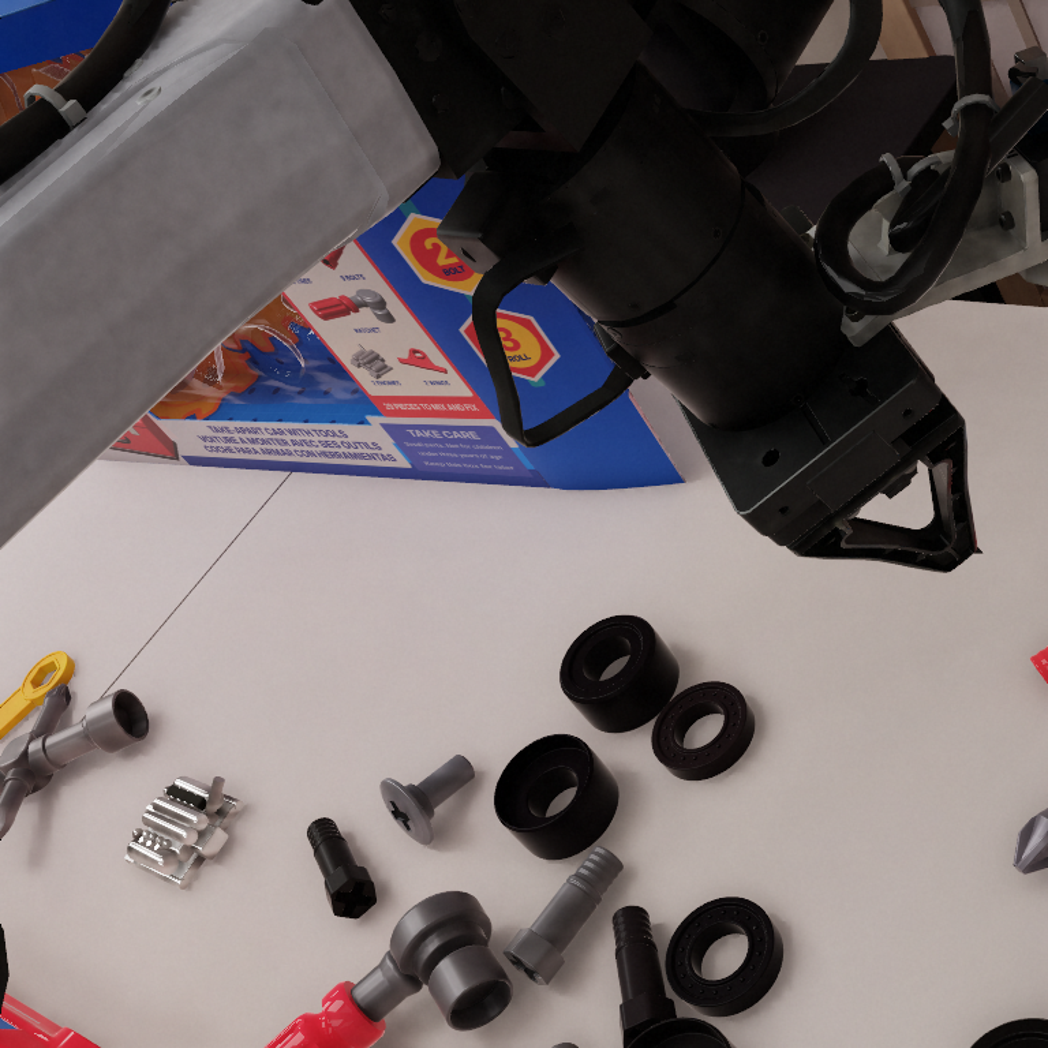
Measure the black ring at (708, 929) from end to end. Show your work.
Physical span ≈ 4.0 cm
Endpoints: (682, 999), (767, 914)
Apparent span = sqrt((767 - 682)^2 + (999 - 914)^2) = 120 px
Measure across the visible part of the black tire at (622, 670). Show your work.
Physical span ≈ 4.5 cm
Endpoints: (580, 713), (658, 635)
Apparent span = sqrt((658 - 580)^2 + (713 - 635)^2) = 110 px
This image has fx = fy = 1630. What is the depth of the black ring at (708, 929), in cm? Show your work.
Depth = focal length * physical span / apparent span = 1630 * 4.0 / 120 = 54.3 cm
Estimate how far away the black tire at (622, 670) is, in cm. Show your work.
Depth = focal length * physical span / apparent span = 1630 * 4.5 / 110 = 66.7 cm
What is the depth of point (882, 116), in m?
1.454
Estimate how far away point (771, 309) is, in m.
0.441
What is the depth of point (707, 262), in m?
0.426
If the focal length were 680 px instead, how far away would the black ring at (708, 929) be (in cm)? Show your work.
Depth = focal length * physical span / apparent span = 680 * 4.0 / 120 = 22.7 cm
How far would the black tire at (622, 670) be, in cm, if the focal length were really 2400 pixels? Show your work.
Depth = focal length * physical span / apparent span = 2400 * 4.5 / 110 = 98.2 cm
